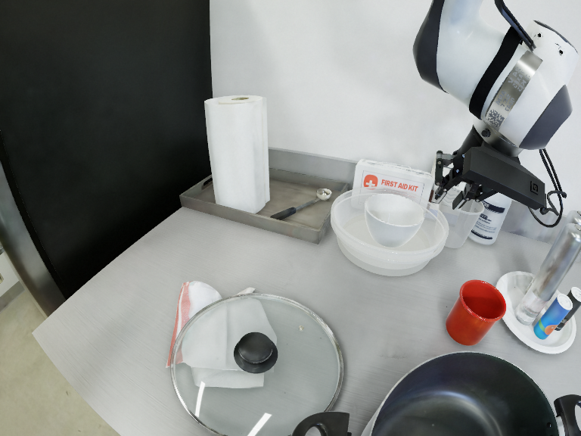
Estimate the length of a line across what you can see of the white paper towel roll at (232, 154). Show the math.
Real span ≈ 14.7 cm
Endpoints: (209, 155), (268, 153)
Span in the image = √((268 − 209)² + (155 − 153)²) = 59 px
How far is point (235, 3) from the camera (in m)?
0.65
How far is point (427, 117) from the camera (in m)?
0.62
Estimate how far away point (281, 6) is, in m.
0.61
